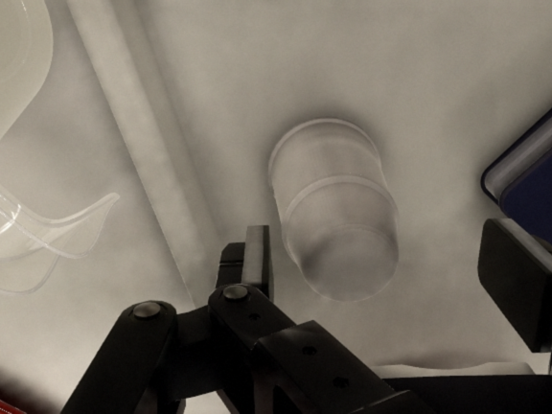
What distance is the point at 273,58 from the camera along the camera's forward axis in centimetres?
20.1

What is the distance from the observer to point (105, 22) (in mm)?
168

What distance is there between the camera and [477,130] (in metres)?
0.217

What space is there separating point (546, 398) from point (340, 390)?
3.6 cm

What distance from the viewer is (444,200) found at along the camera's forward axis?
0.231 metres

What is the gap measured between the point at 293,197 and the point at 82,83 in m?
0.097

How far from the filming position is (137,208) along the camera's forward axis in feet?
0.758

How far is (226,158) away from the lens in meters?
0.219

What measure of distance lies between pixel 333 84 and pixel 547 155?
0.268ft

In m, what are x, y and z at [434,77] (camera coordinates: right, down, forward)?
(0.060, -0.049, 0.207)

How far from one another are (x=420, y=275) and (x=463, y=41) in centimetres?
10.3

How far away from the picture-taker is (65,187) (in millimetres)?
225

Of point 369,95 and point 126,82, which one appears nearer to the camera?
point 126,82

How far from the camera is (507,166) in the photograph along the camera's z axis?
21.3 centimetres

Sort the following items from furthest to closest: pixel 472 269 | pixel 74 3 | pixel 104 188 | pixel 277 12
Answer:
pixel 472 269 → pixel 104 188 → pixel 277 12 → pixel 74 3

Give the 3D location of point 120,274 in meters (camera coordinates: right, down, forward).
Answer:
(-0.071, 0.031, 0.246)
